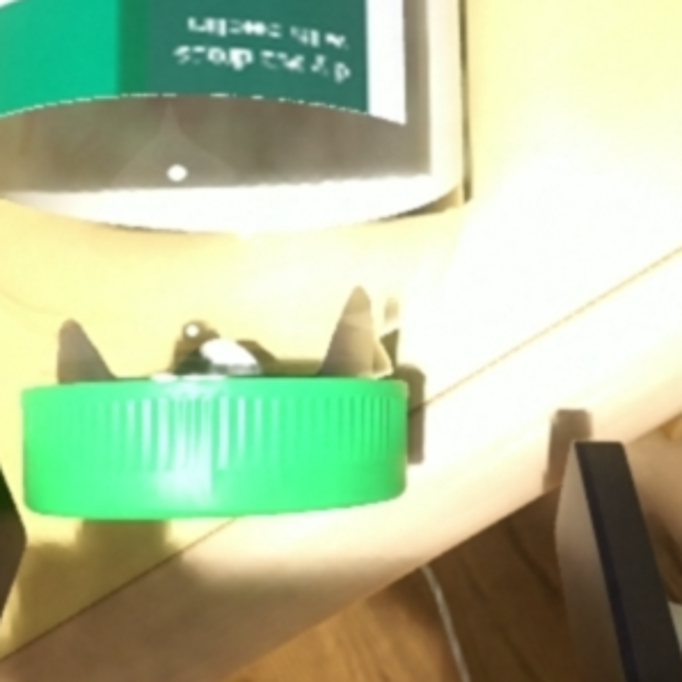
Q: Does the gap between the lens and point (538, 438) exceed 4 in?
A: yep
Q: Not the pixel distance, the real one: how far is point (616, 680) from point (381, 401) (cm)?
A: approx 4.9 cm
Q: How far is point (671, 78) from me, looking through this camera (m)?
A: About 0.172 m.
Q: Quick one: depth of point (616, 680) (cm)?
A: Close to 10.0 cm.
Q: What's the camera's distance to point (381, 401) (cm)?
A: Its depth is about 13.0 cm.
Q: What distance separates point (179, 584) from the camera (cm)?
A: Depth: 18.7 cm.
